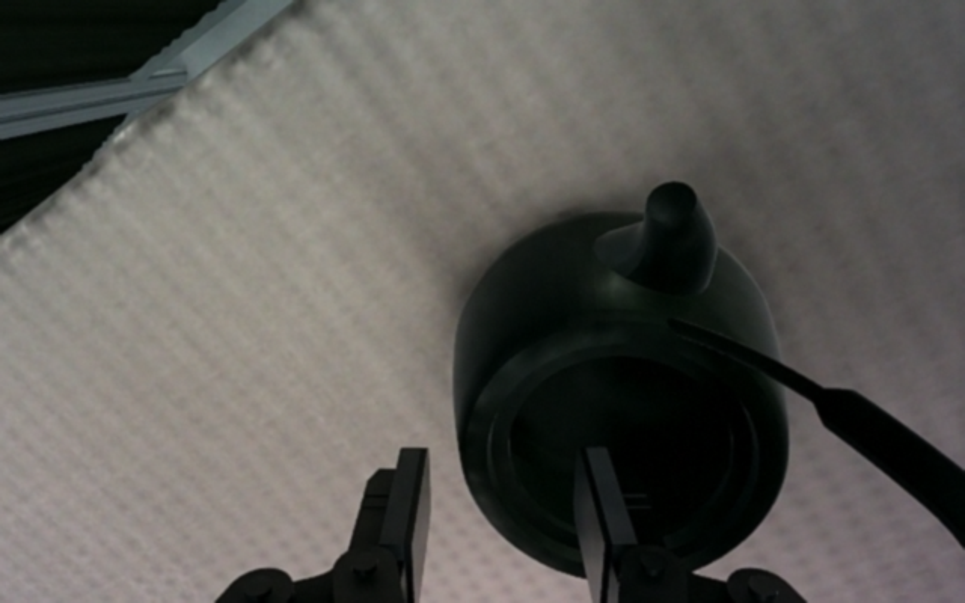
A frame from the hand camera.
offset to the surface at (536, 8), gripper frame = Right 1.0 cm; up 11.1 cm; forward 6.4 cm
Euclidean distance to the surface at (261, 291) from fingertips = 11.2 cm
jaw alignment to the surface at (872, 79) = Right 9.9 cm; up 9.3 cm
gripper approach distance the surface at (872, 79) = 5.2 cm
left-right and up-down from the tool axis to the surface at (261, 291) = Left 7.9 cm; up 2.4 cm
